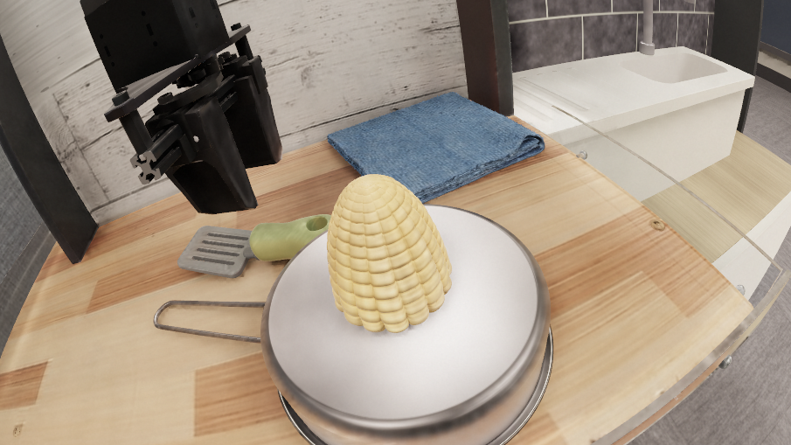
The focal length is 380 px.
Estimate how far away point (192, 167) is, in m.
0.14
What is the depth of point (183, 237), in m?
0.22
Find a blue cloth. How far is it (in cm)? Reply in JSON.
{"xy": [436, 160], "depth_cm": 20.9}
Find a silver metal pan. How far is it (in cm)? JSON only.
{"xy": [443, 391], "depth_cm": 8.4}
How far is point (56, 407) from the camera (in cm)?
12.9
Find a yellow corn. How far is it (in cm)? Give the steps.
Pixel: (369, 256)
Opposite edges: (369, 174), (403, 331)
Apparent size = sqrt((403 - 369)^2 + (331 - 174)^2) = 161 px
Physical size ≈ 4.1 cm
Distance = focal length * physical size / apparent size = 380 * 4.1 / 161 = 9.7 cm
